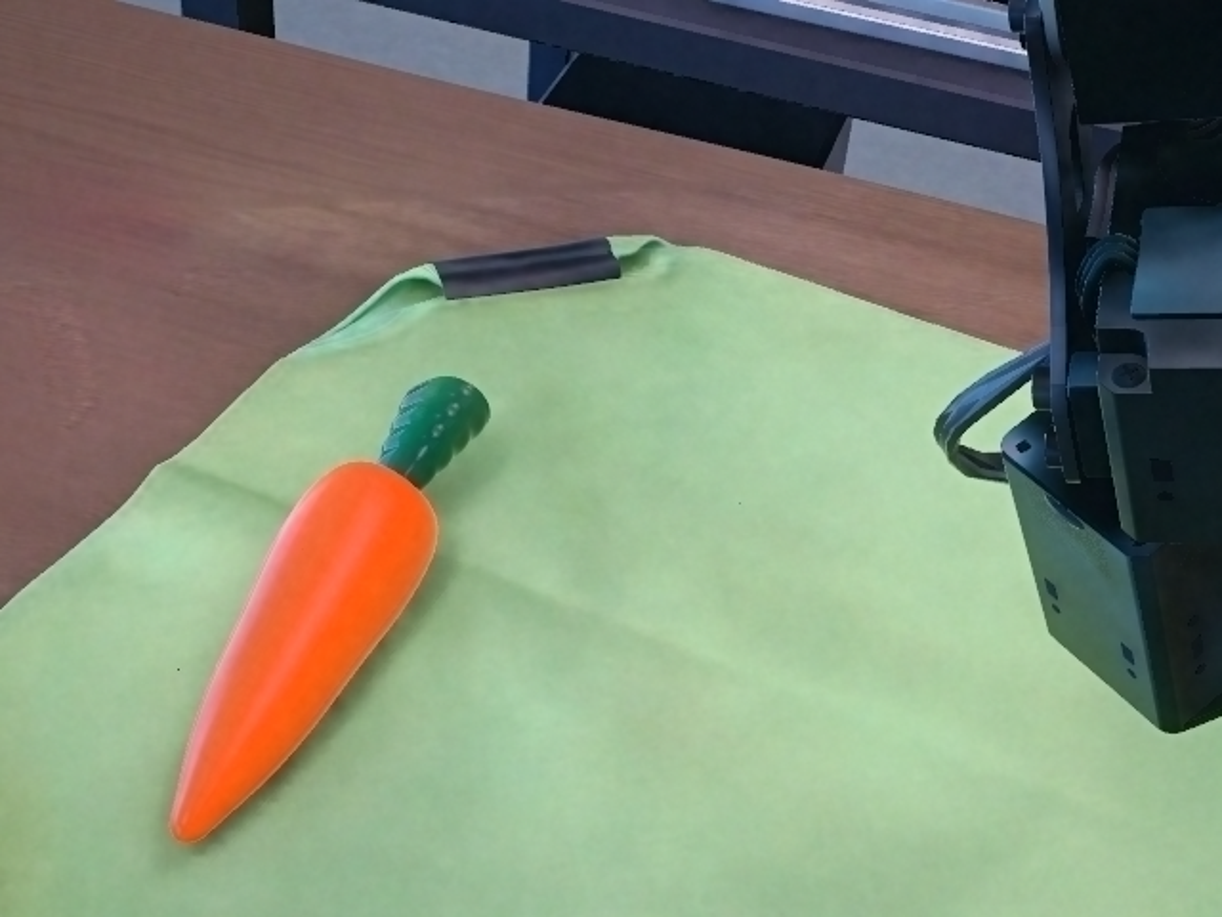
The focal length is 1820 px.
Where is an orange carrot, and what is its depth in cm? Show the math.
Location: (373, 541)
Opposite edges: (259, 573), (377, 643)
Size in pixels = sqrt((377 - 259)^2 + (643 - 573)^2) = 137 px
True size: about 2.8 cm
Distance from the camera = focal length * true size / size in pixels = 1820 * 2.8 / 137 = 37.2 cm
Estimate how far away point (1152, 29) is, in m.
0.192
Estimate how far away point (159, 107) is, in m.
0.538
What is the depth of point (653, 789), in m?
0.362
